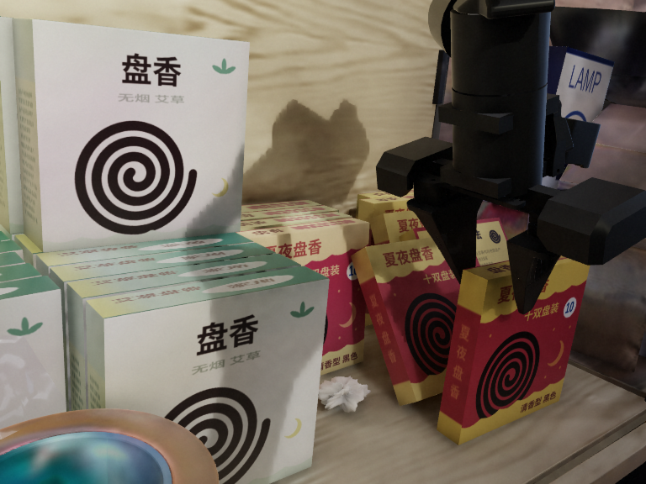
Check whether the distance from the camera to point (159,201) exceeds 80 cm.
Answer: no
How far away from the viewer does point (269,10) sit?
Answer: 54.0 cm
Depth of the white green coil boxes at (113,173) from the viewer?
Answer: 39.7 cm
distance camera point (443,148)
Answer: 45.6 cm
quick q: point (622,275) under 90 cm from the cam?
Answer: yes
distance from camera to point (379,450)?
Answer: 45.3 cm
